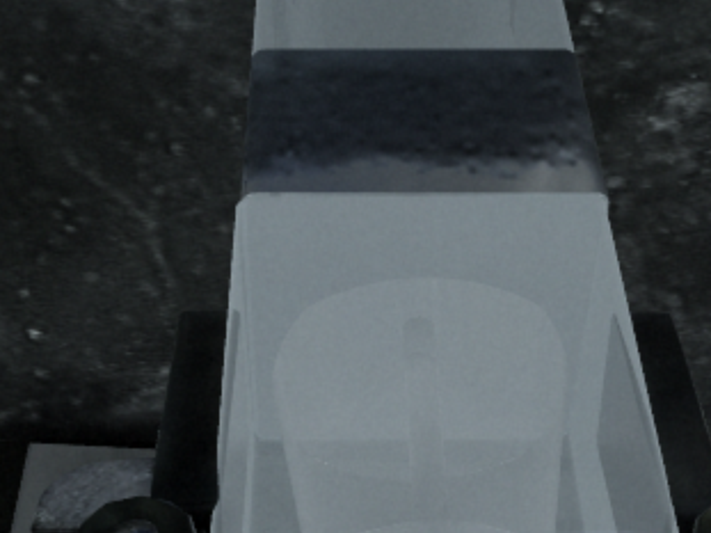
1. i need the depth for the surface at <156, 110>
(Unit: cm) Format: JSON
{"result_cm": 28.5}
2. i need the depth for the surface at <398, 92>
(Unit: cm) Format: JSON
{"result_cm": 19.1}
3. i need the depth for the surface at <195, 252>
(Unit: cm) Format: JSON
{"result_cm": 31.1}
4. i need the depth for the surface at <350, 158>
(Unit: cm) Format: JSON
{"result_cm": 18.0}
5. i need the depth for the surface at <168, 360>
(Unit: cm) Format: JSON
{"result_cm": 33.3}
6. i need the depth for the surface at <222, 353>
(Unit: cm) Format: JSON
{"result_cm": 15.9}
